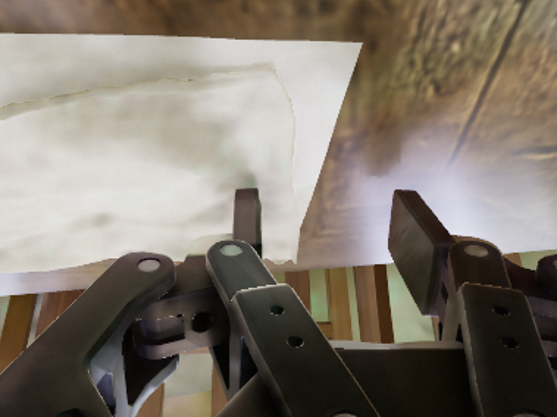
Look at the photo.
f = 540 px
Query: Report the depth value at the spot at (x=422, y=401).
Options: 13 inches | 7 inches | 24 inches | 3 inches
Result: 3 inches
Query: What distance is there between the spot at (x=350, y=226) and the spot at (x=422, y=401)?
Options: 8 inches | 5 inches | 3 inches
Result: 5 inches
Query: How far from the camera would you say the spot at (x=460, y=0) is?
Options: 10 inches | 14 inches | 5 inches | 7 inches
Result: 5 inches
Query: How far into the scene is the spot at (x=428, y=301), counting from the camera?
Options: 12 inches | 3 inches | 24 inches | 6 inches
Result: 6 inches
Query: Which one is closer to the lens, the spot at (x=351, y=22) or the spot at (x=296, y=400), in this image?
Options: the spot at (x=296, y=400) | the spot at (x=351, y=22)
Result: the spot at (x=296, y=400)
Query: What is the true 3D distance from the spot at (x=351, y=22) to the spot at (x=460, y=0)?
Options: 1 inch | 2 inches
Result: 1 inch
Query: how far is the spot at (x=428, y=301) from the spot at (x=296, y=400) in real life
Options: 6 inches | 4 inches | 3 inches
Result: 3 inches
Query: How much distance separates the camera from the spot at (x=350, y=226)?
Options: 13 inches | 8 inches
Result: 8 inches
